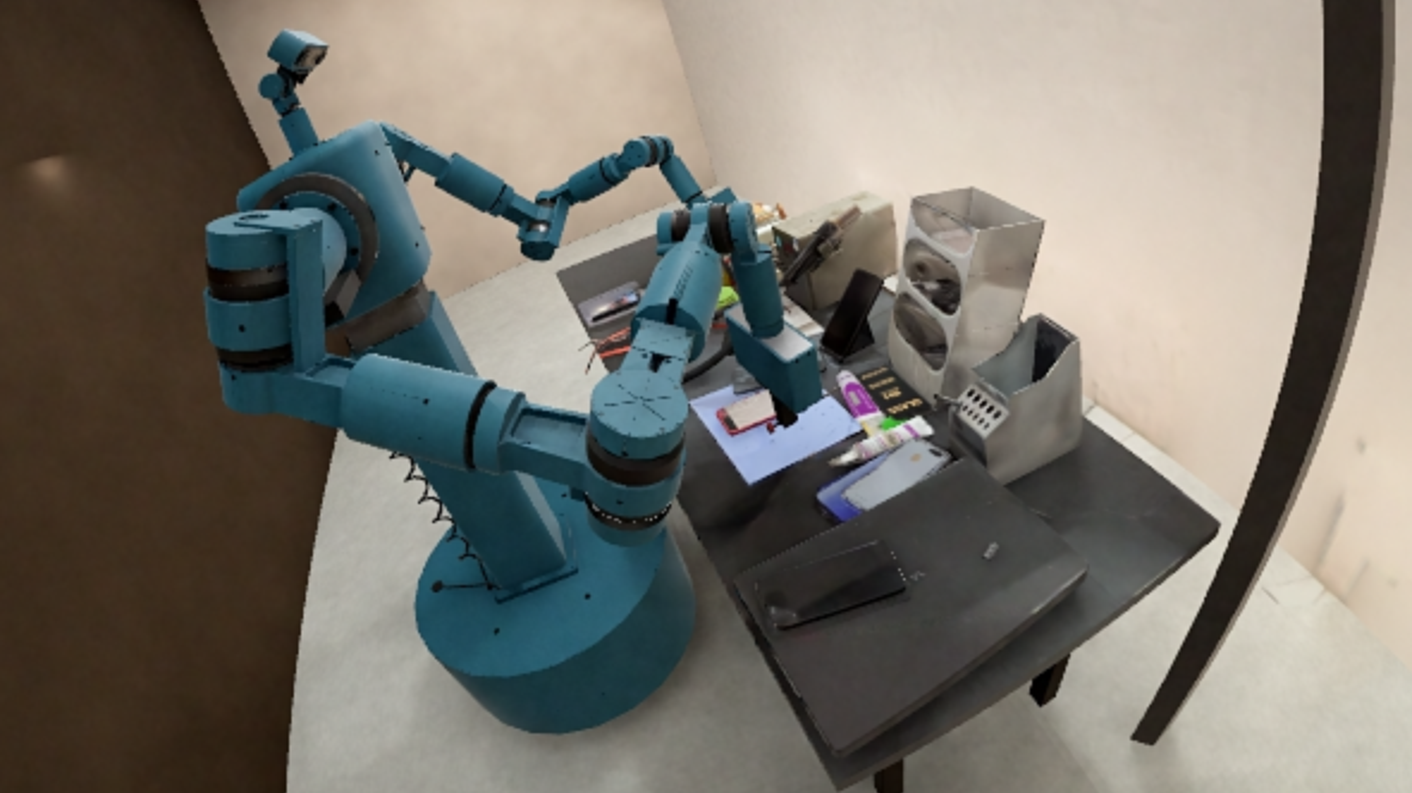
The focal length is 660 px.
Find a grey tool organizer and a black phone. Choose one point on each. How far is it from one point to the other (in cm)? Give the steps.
Grey tool organizer: at (1028, 426), depth ≈ 73.6 cm
Black phone: at (806, 581), depth ≈ 70.1 cm
Offset in the image plane ≈ 34.2 cm
Depth offset = 73.6 - 70.1 = 3.5 cm
Distance = √(offset in the image plane² + depth offset²) = √(34.2² + 3.5²) = 34.4 cm
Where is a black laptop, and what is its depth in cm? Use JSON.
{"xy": [928, 533], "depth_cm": 70.8}
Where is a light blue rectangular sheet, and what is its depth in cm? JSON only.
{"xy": [792, 450], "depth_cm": 95.3}
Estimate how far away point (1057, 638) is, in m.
0.599
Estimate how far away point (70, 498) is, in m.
0.983
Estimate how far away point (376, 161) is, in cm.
76.6
